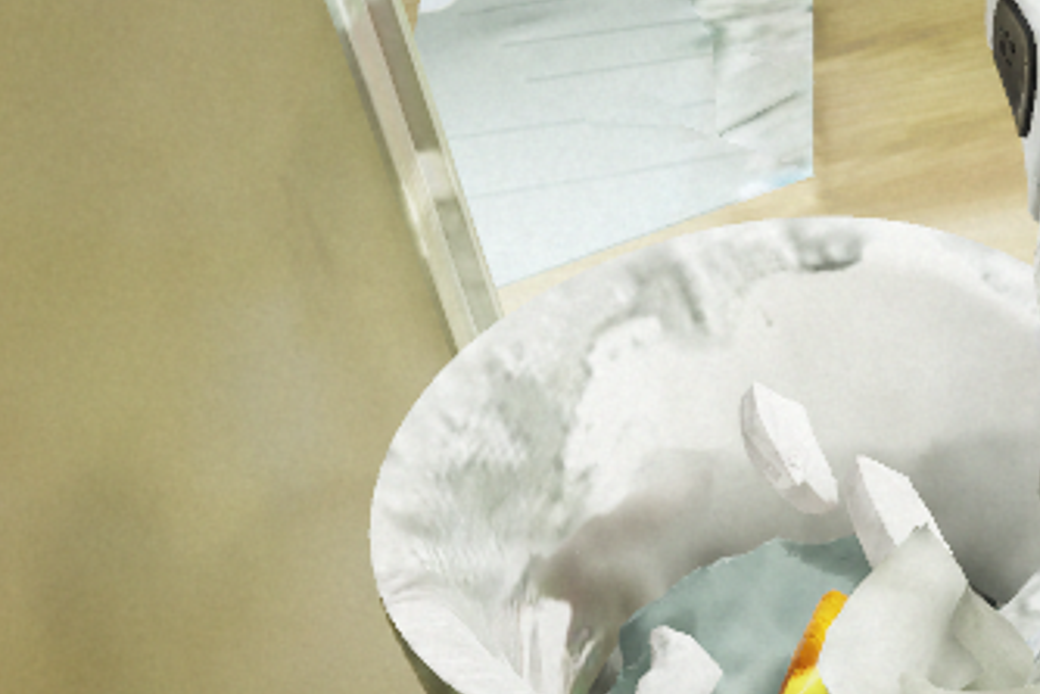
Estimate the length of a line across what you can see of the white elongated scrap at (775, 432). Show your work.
Real size ≈ 5.3 cm
Edge pixels: (754, 382), (810, 512)
Size in the image = √((810 - 754)² + (512 - 382)²) = 142 px
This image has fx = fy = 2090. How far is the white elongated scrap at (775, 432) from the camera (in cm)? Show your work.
Depth = focal length × real size / size in the image = 2090 × 5.3 / 142 = 78.0 cm
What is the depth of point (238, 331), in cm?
127.8
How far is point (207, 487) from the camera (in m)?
1.184
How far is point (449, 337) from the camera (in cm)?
178.3
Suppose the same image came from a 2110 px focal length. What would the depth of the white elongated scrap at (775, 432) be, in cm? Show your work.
Depth = focal length × real size / size in the image = 2110 × 5.3 / 142 = 78.8 cm
